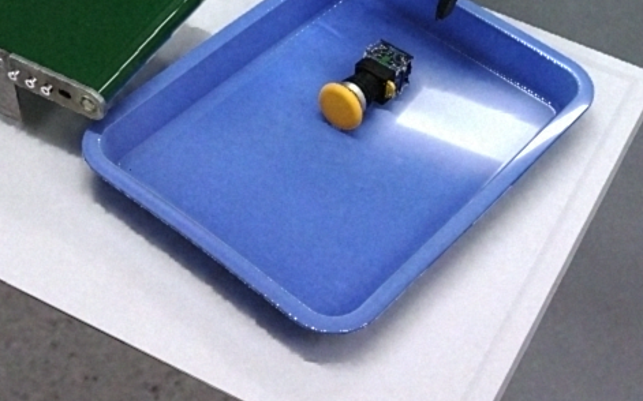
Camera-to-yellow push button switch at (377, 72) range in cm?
93.1 cm.
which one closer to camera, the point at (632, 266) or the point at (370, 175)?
The point at (370, 175).
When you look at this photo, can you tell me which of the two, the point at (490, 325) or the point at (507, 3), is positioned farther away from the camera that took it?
The point at (507, 3).
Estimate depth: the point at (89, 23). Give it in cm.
89.8 cm.
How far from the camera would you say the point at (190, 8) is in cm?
92.4 cm.
